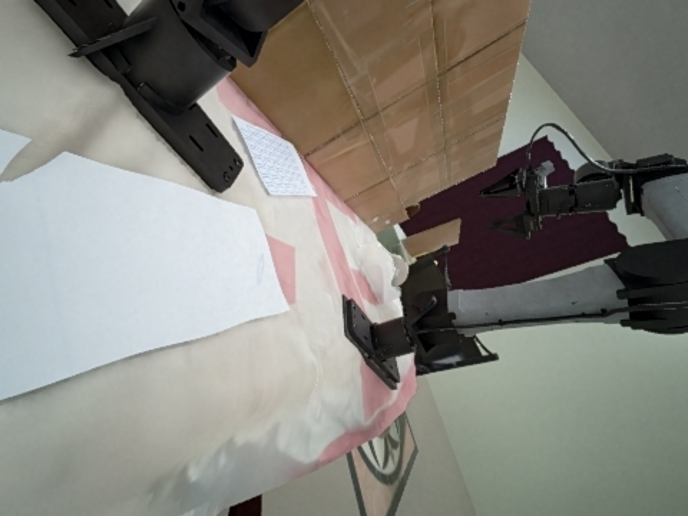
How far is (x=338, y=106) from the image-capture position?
471mm

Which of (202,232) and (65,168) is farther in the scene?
(202,232)

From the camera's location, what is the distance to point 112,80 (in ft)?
0.592

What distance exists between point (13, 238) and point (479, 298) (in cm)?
47.2

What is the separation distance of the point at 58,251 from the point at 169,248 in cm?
5.8

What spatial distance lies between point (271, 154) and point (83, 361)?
0.355 meters

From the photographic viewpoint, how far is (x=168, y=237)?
0.570 feet

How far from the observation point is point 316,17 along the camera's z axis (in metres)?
0.346

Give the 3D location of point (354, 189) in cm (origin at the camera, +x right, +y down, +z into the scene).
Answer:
(2.6, -18.0, 70.7)

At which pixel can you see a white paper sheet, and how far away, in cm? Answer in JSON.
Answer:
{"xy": [161, 263], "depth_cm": 16.1}

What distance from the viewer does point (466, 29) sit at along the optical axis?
1.383ft

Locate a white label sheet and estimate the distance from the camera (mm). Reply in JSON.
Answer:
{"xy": [278, 175], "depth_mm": 391}

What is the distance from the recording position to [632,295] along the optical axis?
0.324m

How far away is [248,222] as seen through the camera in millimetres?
268

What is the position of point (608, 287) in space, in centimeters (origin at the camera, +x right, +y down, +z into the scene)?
(31.1, 3.5, 33.7)

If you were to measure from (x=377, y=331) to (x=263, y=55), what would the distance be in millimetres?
452

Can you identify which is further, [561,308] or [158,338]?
[561,308]

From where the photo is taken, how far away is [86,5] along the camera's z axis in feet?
0.569
